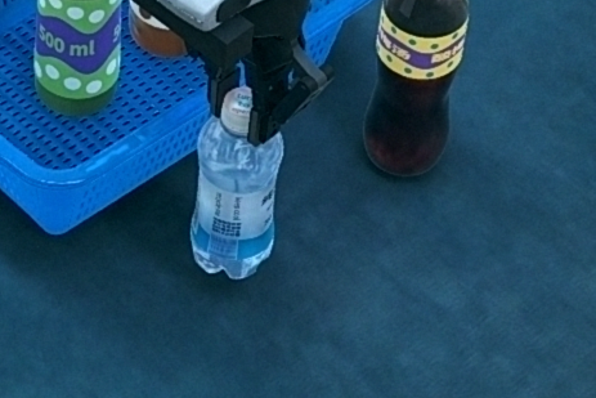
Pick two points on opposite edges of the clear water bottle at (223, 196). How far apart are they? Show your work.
Real size ≈ 5.4 cm
Edge pixels: (197, 194), (272, 202)
Size in pixels = √((272 - 197)² + (202 - 194)²) = 75 px
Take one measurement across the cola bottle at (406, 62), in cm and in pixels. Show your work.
Real size ≈ 6.0 cm
Edge pixels: (375, 57), (456, 70)
Size in pixels = √((456 - 375)² + (70 - 57)²) = 82 px
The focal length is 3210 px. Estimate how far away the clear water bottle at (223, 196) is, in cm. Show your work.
Distance from the camera = focal length × real size / size in pixels = 3210 × 5.4 / 75 = 231.1 cm
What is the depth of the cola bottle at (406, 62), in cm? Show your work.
Distance from the camera = focal length × real size / size in pixels = 3210 × 6.0 / 82 = 234.9 cm
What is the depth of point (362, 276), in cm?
237.2
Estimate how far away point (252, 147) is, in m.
2.23
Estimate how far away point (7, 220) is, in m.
2.39
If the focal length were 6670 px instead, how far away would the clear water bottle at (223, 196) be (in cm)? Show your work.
Distance from the camera = focal length × real size / size in pixels = 6670 × 5.4 / 75 = 480.2 cm
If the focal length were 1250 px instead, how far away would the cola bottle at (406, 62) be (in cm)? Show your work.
Distance from the camera = focal length × real size / size in pixels = 1250 × 6.0 / 82 = 91.5 cm
